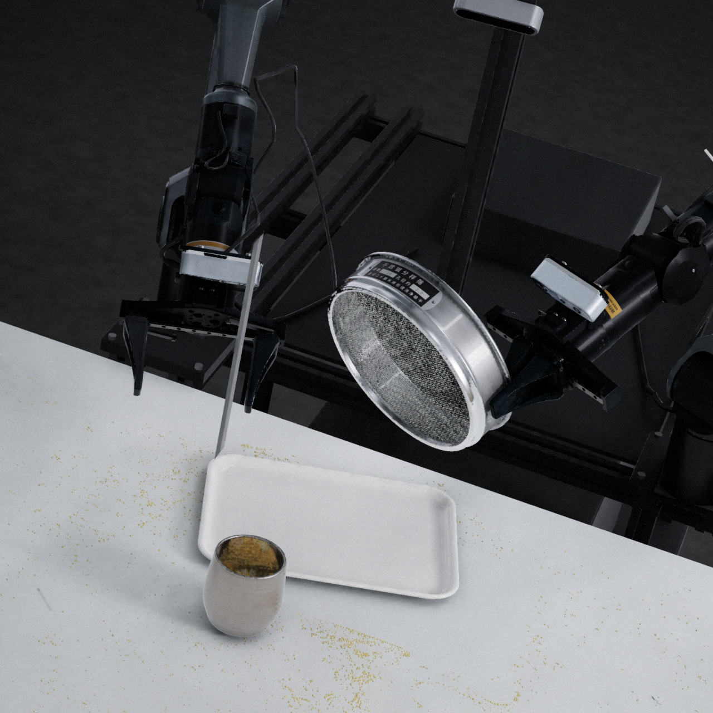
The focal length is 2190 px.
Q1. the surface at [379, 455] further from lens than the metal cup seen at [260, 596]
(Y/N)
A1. Y

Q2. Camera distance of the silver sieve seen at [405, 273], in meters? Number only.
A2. 2.02

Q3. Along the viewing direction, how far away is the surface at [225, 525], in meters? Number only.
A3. 2.18

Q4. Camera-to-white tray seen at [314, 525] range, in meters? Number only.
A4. 2.21

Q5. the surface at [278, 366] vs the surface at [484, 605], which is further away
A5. surface at [278, 366]

